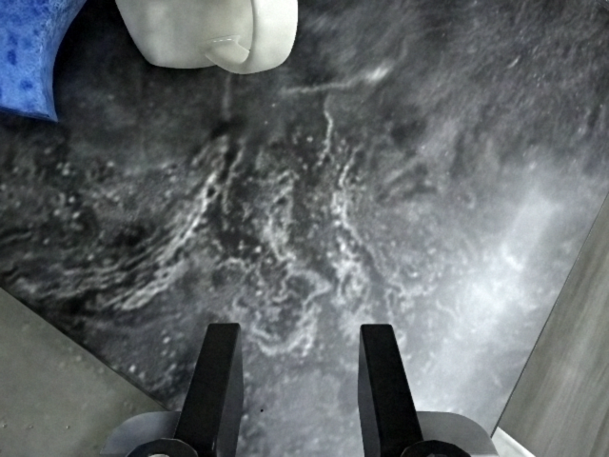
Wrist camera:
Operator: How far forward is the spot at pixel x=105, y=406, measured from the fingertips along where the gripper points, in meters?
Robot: 0.172 m
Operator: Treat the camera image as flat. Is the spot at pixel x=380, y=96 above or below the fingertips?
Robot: above
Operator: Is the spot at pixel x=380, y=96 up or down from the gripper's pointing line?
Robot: up
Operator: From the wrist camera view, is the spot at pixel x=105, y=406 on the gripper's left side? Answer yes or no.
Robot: yes
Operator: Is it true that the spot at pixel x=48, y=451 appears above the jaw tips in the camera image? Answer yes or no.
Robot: no
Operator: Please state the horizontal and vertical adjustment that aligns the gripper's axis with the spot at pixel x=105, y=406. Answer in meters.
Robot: 0.130 m to the left, then 0.156 m down
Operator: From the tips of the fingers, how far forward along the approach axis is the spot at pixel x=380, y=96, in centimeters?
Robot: 18.7 cm
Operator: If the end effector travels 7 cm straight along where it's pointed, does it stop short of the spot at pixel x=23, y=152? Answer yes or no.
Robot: yes
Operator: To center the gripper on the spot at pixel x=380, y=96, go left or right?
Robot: right
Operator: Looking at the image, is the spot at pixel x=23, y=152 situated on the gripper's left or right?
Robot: left
